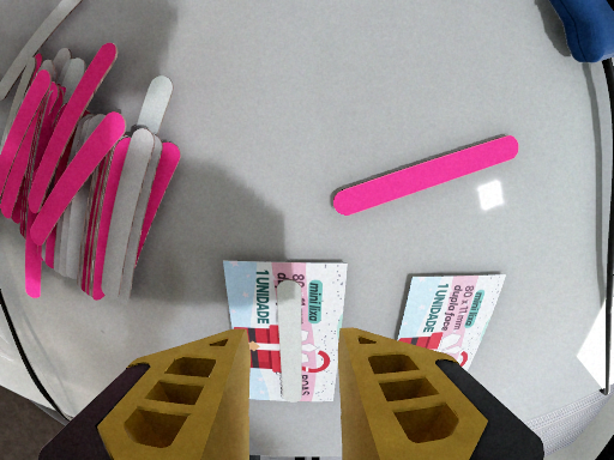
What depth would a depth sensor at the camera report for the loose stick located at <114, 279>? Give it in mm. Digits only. 118
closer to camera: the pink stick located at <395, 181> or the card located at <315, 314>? pink stick
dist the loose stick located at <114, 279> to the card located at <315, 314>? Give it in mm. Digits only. 92
